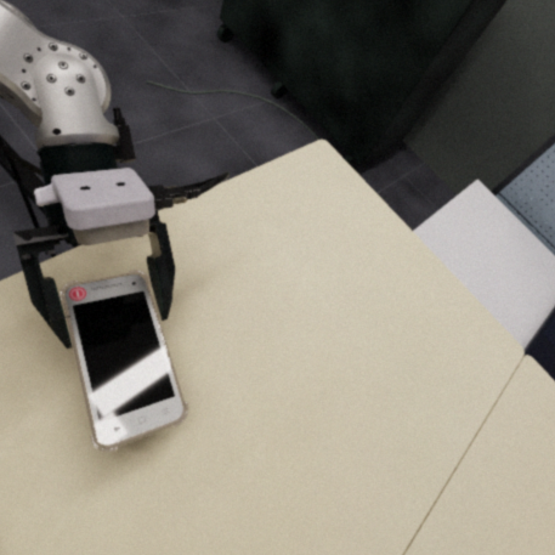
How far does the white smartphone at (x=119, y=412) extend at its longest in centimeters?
12.6 centimetres
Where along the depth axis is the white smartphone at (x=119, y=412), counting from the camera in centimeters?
30.2 centimetres
